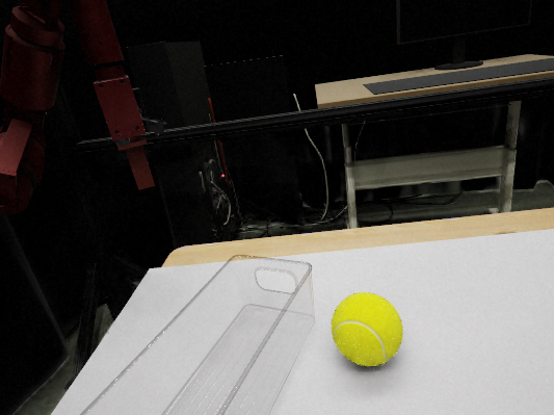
Find the distance between the clear plastic bin at <217, 346> and the yellow tennis ball at <361, 343>.

Best guess: 16.0 centimeters.

Let's figure out how wide the yellow tennis ball is.

My estimate is 6.6 centimeters.

What's the depth to the clear plastic bin at <217, 346>?

Close to 39.8 centimeters.

Please tell me the depth of the yellow tennis ball as seen from the camera.

Around 32.2 centimeters.

